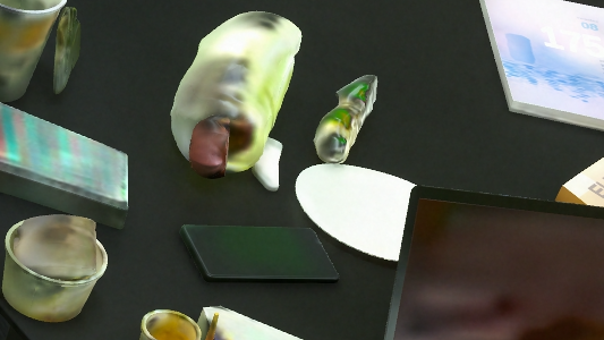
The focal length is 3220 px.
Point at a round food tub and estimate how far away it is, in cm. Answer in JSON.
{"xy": [53, 255], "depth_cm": 349.2}
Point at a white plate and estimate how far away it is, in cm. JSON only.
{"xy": [324, 197], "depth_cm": 388.0}
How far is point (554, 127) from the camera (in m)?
4.185
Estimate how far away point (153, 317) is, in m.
3.520
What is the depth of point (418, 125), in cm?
408.5
